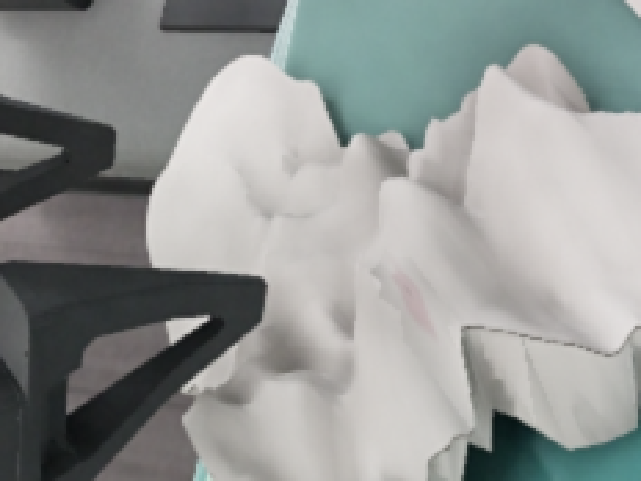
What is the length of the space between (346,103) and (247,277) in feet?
0.489

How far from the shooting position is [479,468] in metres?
0.371

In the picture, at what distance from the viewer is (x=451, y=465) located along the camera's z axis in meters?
0.333

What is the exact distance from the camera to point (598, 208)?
324 mm

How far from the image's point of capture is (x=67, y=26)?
1151 mm

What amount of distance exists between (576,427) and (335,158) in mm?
140

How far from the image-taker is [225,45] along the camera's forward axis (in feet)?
3.443

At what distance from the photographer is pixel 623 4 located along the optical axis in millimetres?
374

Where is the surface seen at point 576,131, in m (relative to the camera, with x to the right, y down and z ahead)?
(0.079, -0.033, 0.319)

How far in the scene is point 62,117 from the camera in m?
0.348

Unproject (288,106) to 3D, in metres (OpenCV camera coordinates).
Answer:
(-0.012, -0.054, 0.431)

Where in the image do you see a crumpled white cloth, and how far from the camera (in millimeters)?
(537, 250), 338 millimeters

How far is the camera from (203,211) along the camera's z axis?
0.440 metres
